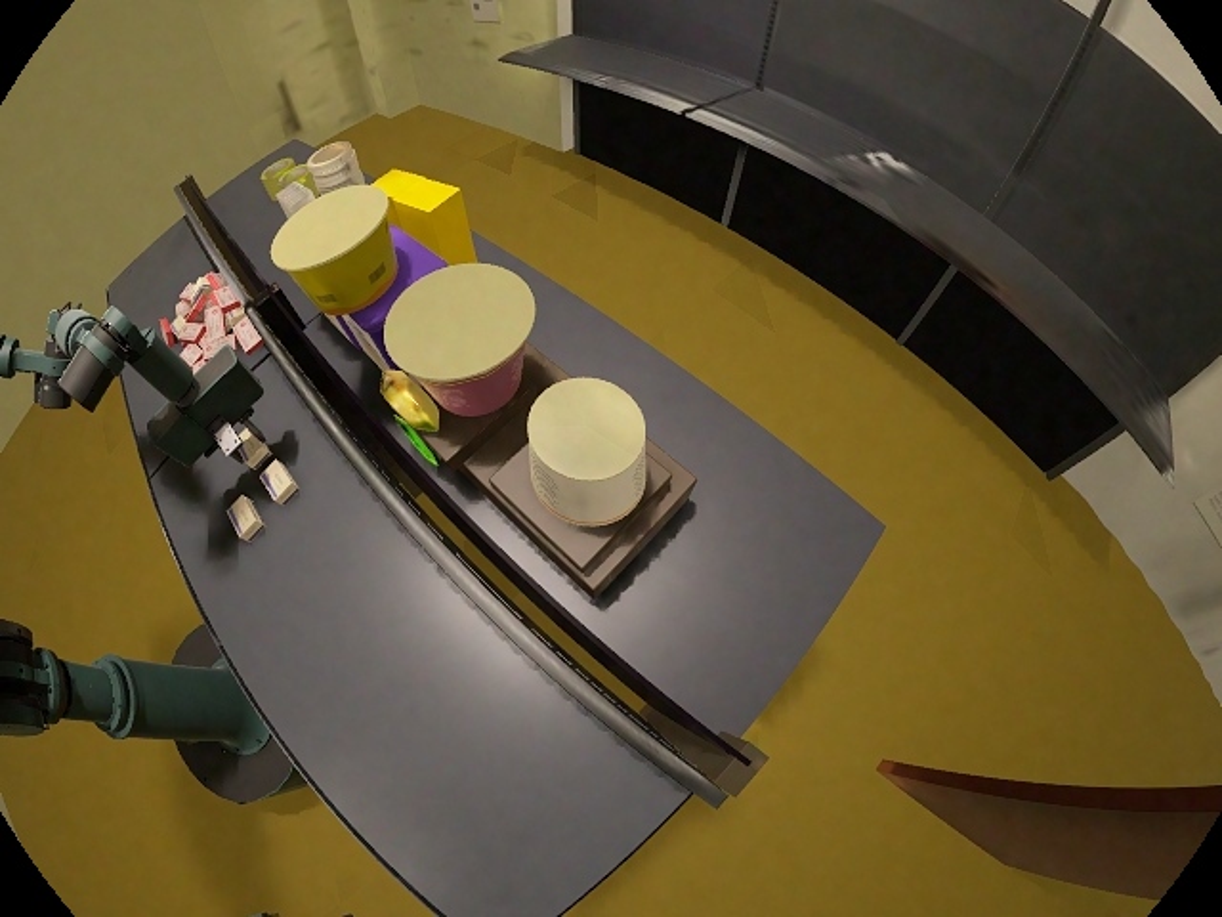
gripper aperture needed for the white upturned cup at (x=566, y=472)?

About 0.100 m across.

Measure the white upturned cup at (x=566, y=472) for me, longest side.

Around 0.143 m, longest side.

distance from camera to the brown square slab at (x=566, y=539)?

0.479 m, roughly.

